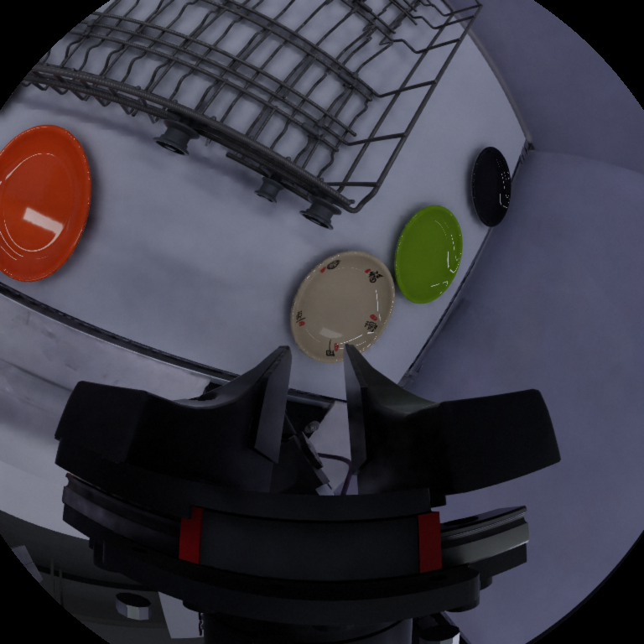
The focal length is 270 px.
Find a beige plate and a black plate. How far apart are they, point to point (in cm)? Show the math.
Beige plate: pixel (356, 292), depth: about 34.4 cm
Black plate: pixel (485, 178), depth: about 36.7 cm
Gap across the image: about 33.2 cm
Depth gap = 36.7 - 34.4 = 2.3 cm
Distance = sqrt(gap across the image^2 + depth gap^2) = sqrt(33.2^2 + 2.3^2) = 33.3 cm
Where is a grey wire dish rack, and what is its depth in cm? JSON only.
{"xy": [176, 137], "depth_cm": 12.1}
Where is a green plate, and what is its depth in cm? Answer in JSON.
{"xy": [419, 248], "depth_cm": 36.2}
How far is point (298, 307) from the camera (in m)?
0.304
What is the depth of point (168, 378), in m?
0.277
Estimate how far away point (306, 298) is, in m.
0.312
